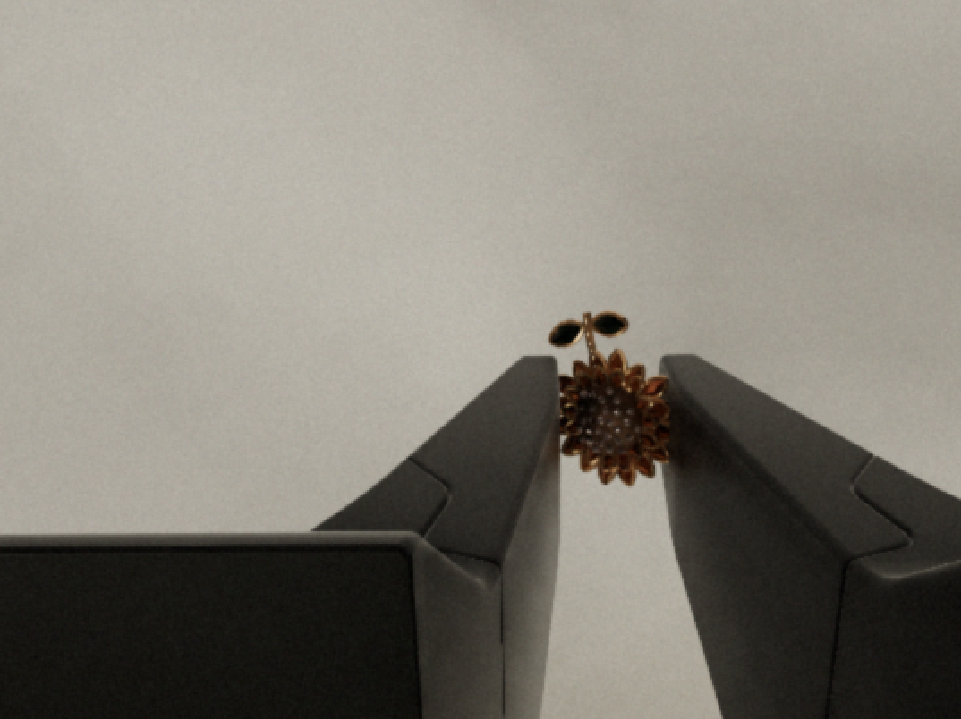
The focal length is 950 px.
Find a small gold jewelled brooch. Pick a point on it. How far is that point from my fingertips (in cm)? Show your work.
Where the fingertips would meet: pixel (596, 399), depth ≈ 11.2 cm
Small gold jewelled brooch: pixel (618, 401), depth ≈ 10.2 cm
Forward = object depth - fingertip depth = 10.2 - 11.2 = -1.0 cm
Right of the fingertips ≈ 0.2 cm
Down from the fingertips ≈ -0.1 cm
Straight-line distance = sqrt(forward^2 + right^2 + down^2) = sqrt((-1.0)^2 + 0.2^2 + (-0.1)^2) = 1.0 cm
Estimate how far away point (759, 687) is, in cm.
7.6
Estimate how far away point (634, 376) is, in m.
0.102
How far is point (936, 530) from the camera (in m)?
0.063
